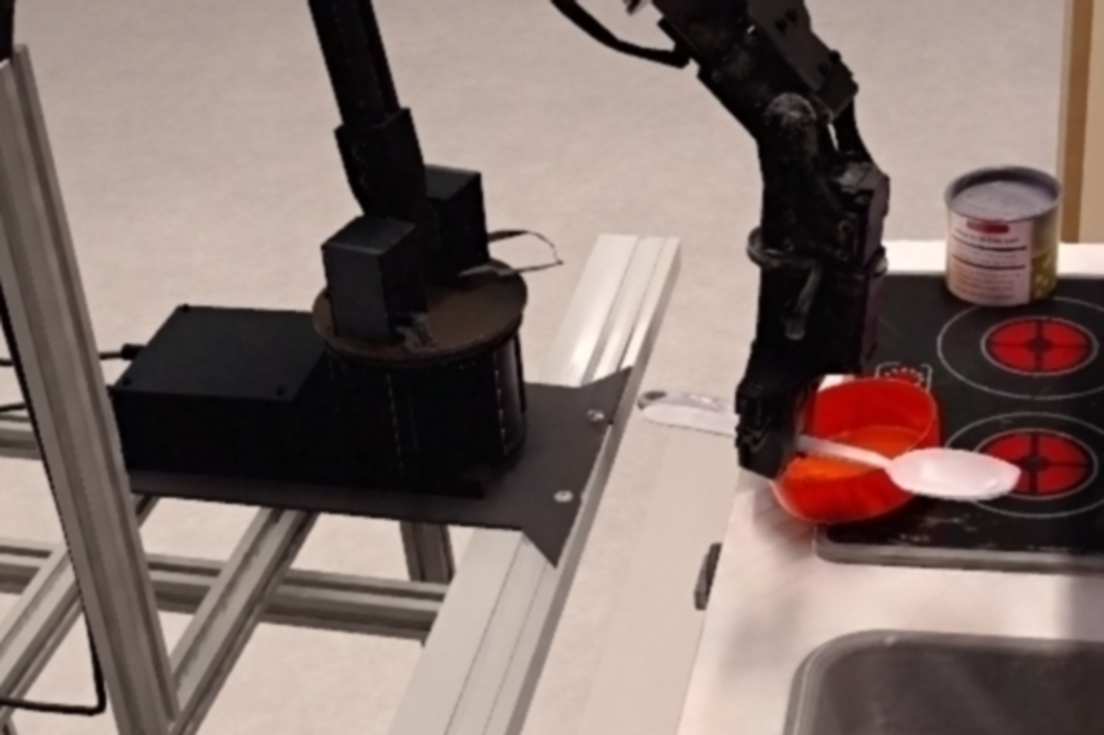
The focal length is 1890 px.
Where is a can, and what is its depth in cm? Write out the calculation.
Location: (1011, 252)
Edge pixels: (946, 255), (1058, 255)
Apparent span = 1058 - 946 = 112 px
Actual span ~ 6.1 cm
Distance = focal length * actual span / apparent span = 1890 * 6.1 / 112 = 102.9 cm
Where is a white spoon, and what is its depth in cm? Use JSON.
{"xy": [917, 475], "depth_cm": 81.9}
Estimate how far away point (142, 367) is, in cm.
92.5
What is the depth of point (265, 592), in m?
0.873
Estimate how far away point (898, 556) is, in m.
0.883
